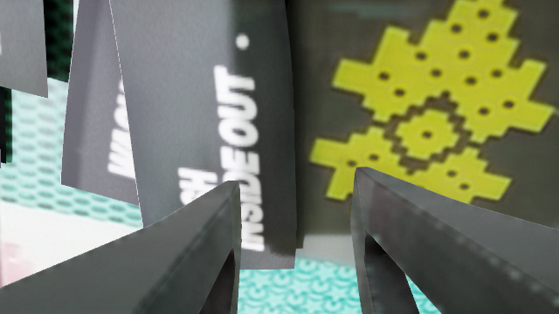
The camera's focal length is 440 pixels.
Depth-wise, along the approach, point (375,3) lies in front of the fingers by 2.8 cm.
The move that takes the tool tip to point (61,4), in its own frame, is 5.3 cm to the left, 3.5 cm up and 2.7 cm forward.
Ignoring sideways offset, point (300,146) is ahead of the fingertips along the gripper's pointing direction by 2.8 cm.
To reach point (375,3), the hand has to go right.
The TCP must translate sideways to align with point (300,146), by 0.2 cm to the right.
